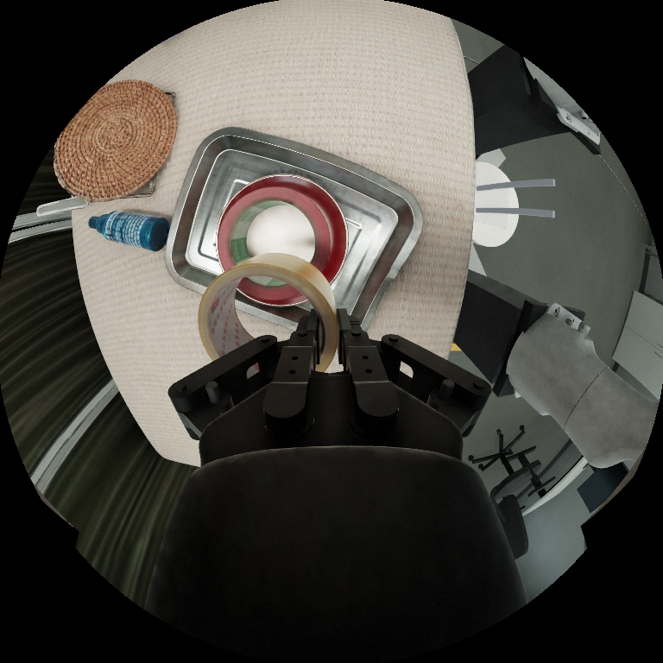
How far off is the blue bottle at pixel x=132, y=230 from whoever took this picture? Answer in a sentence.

Seen from the camera, the blue bottle at pixel x=132, y=230 lies at a depth of 17.2 cm.

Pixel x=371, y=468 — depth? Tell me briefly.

The z-distance from the camera to pixel x=371, y=468 is 2.5 cm.

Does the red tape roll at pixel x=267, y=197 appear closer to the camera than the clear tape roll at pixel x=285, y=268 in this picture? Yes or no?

No.

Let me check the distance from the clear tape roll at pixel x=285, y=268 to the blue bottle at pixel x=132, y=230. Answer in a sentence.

From the clear tape roll at pixel x=285, y=268 to the blue bottle at pixel x=132, y=230 it is 21.6 cm.

